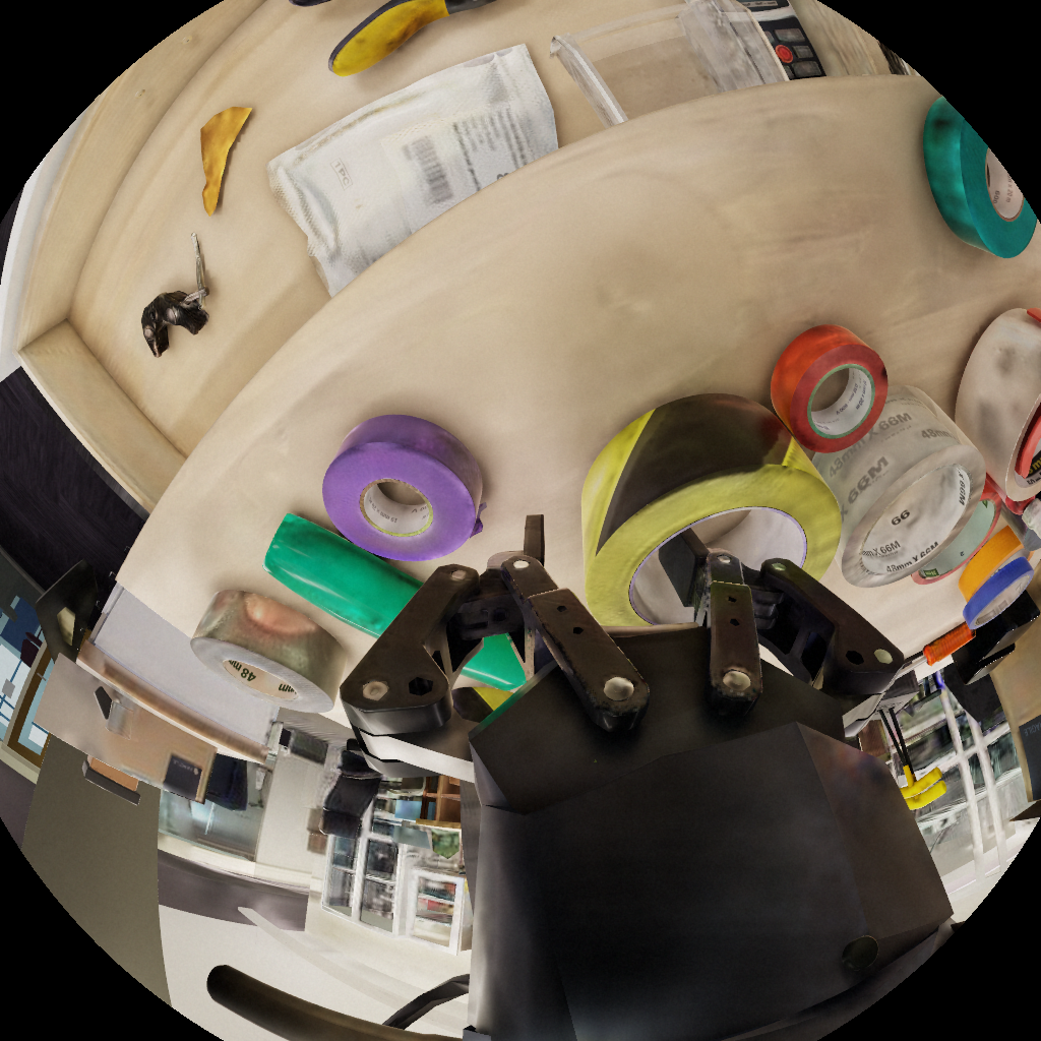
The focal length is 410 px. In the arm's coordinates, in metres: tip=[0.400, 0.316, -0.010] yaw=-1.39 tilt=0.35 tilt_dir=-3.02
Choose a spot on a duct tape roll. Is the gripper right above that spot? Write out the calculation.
Duct tape roll: at (285, 676)
Going straight down, the gripper lands at: (595, 489)
Gap right in the picture ≈ -0.220 m
Gap up in the picture ≈ -0.149 m
Picture right, in the arm's axes = (cos(yaw), sin(yaw)) = (cos(-1.39), sin(-1.39)) = (0.180, -0.984)
Picture up, in the arm's axes = (-sin(yaw), cos(yaw)) = (0.984, 0.180)
Move = gap right × picture right + gap up × picture up = -0.220 × (0.180, -0.984) + (-0.149) × (0.984, 0.180) = (-0.186, 0.190) m
Target = tip + move = (0.400, 0.316) + (-0.186, 0.190) = (0.214, 0.506) m
Distance to move = √((-0.186)² + 0.190²) = 0.266 m
Lined up (within 0.02 m)? 0.266 ≥ 0.02, so no
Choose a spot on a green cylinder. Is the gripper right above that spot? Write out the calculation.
Green cylinder: at (346, 571)
Going straight down, the gripper lands at: (595, 489)
Gap right in the picture ≈ -0.129 m
Gap up in the picture ≈ -0.040 m
Picture right, in the arm's axes = (cos(yaw), sin(yaw)) = (cos(-1.39), sin(-1.39)) = (0.180, -0.984)
Picture up, in the arm's axes = (-sin(yaw), cos(yaw)) = (0.984, 0.180)
Move = gap right × picture right + gap up × picture up = -0.129 × (0.180, -0.984) + (-0.040) × (0.984, 0.180) = (-0.063, 0.120) m
Target = tip + move = (0.400, 0.316) + (-0.063, 0.120) = (0.337, 0.436) m
Distance to move = √((-0.063)² + 0.120²) = 0.136 m
Lined up (within 0.02 m)? 0.136 ≥ 0.02, so no
